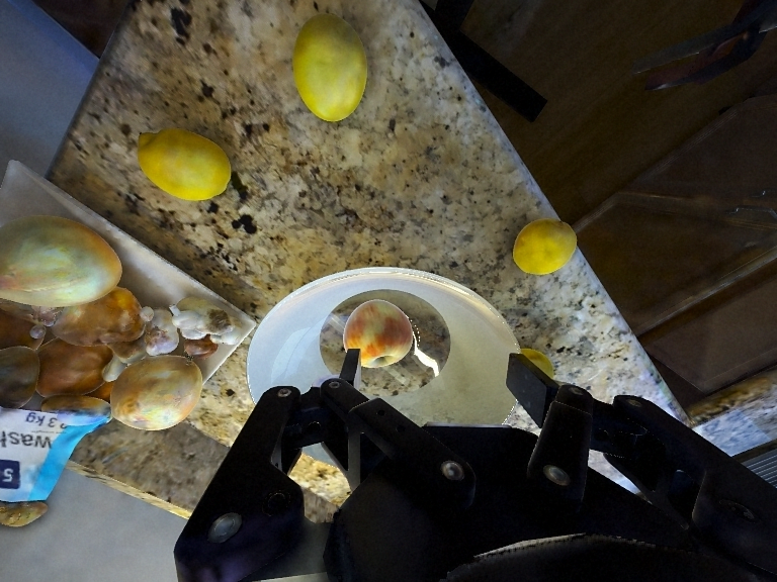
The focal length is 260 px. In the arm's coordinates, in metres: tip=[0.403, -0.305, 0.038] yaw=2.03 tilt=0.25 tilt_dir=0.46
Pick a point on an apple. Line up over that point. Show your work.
Apple: pixel (367, 332)
Going straight down, the gripper lands at: (413, 280)
Offset right in the picture ≈ -0.047 m
Offset up in the picture ≈ -0.053 m
Picture right, in the arm's axes = (cos(yaw), sin(yaw)) = (cos(2.03), sin(2.03)) = (-0.443, 0.896)
Picture up, in the arm's axes = (-sin(yaw), cos(yaw)) = (-0.896, -0.443)
Move = offset right × picture right + offset up × picture up = -0.047 × (-0.443, 0.896) + (-0.053) × (-0.896, -0.443) = (0.068, -0.019) m
New position = tip + move = (0.403, -0.305) + (0.068, -0.019) = (0.471, -0.324) m
Distance to move = √(0.068² + (-0.019)²) = 0.071 m
Lined up already (within 0.02 m)? 0.071 ≥ 0.02, so no
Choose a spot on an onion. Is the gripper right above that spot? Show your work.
Onion: pixel (45, 254)
Going straight down, the gripper lands at: (413, 280)
Offset right in the picture ≈ -0.338 m
Offset up in the picture ≈ 0.024 m
Picture right, in the arm's axes = (cos(yaw), sin(yaw)) = (cos(2.03), sin(2.03)) = (-0.443, 0.896)
Picture up, in the arm's axes = (-sin(yaw), cos(yaw)) = (-0.896, -0.443)
Move = offset right × picture right + offset up × picture up = -0.338 × (-0.443, 0.896) + 0.024 × (-0.896, -0.443) = (0.128, -0.313) m
New position = tip + move = (0.403, -0.305) + (0.128, -0.313) = (0.531, -0.618) m
Distance to move = √(0.128² + (-0.313)²) = 0.338 m
Lined up (within 0.02 m)? 0.338 ≥ 0.02, so no
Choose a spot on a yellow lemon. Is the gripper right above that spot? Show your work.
Yellow lemon: pixel (335, 77)
Going straight down, the gripper lands at: (413, 280)
Offset right in the picture ≈ -0.075 m
Offset up in the picture ≈ 0.169 m
Picture right, in the arm's axes = (cos(yaw), sin(yaw)) = (cos(2.03), sin(2.03)) = (-0.443, 0.896)
Picture up, in the arm's axes = (-sin(yaw), cos(yaw)) = (-0.896, -0.443)
Move = offset right × picture right + offset up × picture up = -0.075 × (-0.443, 0.896) + 0.169 × (-0.896, -0.443) = (-0.118, -0.142) m
New position = tip + move = (0.403, -0.305) + (-0.118, -0.142) = (0.285, -0.447) m
Distance to move = √((-0.118)² + (-0.142)²) = 0.185 m
Lined up (within 0.02 m)? 0.185 ≥ 0.02, so no
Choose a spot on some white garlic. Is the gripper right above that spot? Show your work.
White garlic: pixel (204, 316)
Going straight down, the gripper lands at: (413, 280)
Offset right in the picture ≈ -0.238 m
Offset up in the picture ≈ -0.059 m
Picture right, in the arm's axes = (cos(yaw), sin(yaw)) = (cos(2.03), sin(2.03)) = (-0.443, 0.896)
Picture up, in the arm's axes = (-sin(yaw), cos(yaw)) = (-0.896, -0.443)
Move = offset right × picture right + offset up × picture up = -0.238 × (-0.443, 0.896) + (-0.059) × (-0.896, -0.443) = (0.158, -0.187) m
New position = tip + move = (0.403, -0.305) + (0.158, -0.187) = (0.561, -0.492) m
Distance to move = √(0.158² + (-0.187)²) = 0.245 m
Lined up (within 0.02 m)? 0.245 ≥ 0.02, so no
